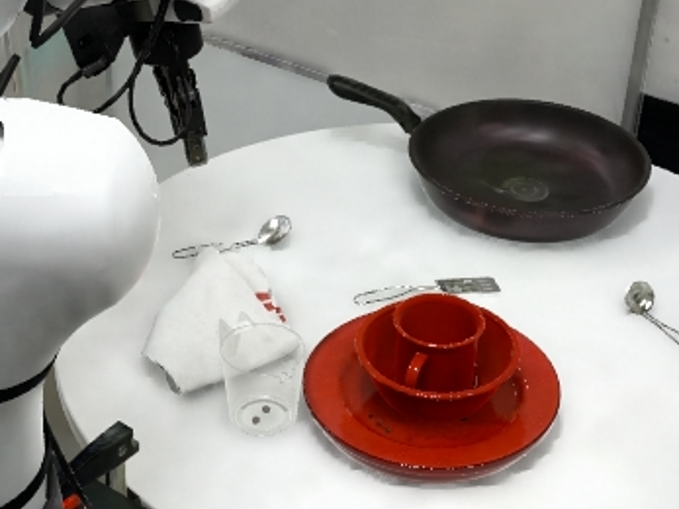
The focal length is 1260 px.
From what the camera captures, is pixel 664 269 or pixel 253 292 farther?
pixel 664 269

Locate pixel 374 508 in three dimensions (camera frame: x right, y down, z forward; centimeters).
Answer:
(3.3, 23.5, 115.8)

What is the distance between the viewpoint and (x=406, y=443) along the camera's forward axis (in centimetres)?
121.1

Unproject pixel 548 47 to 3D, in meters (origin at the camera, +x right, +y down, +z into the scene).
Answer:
(0.333, -0.328, 2.006)

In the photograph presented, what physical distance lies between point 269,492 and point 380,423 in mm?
134

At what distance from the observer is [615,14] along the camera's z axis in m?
1.913

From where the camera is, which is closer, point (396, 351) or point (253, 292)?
point (396, 351)

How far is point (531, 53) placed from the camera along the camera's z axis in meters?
2.030

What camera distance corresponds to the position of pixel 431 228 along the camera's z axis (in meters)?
1.576

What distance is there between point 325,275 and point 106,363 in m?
0.290

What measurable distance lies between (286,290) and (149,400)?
24.2cm

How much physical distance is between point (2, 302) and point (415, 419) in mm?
699

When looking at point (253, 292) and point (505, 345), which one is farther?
point (253, 292)

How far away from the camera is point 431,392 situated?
3.883 ft

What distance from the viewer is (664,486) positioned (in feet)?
3.912

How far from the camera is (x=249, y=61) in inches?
93.81

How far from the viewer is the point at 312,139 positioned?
1763mm
